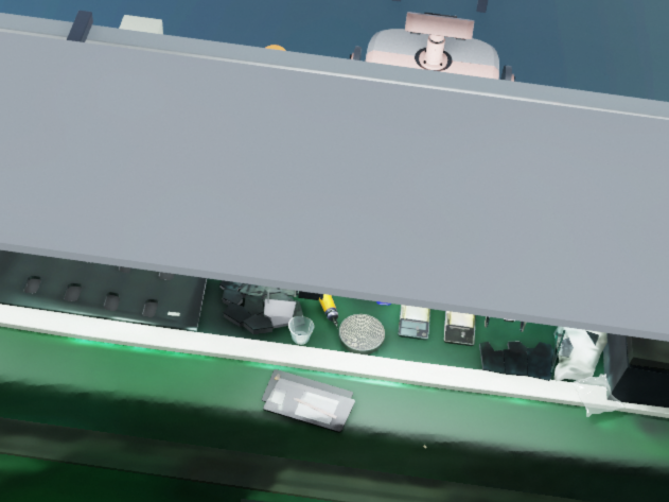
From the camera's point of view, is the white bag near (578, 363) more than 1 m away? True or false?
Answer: true
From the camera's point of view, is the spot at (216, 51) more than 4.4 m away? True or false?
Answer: false
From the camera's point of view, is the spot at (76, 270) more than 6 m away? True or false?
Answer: false
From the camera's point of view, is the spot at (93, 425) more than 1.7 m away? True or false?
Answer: true
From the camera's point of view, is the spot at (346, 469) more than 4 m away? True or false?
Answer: false
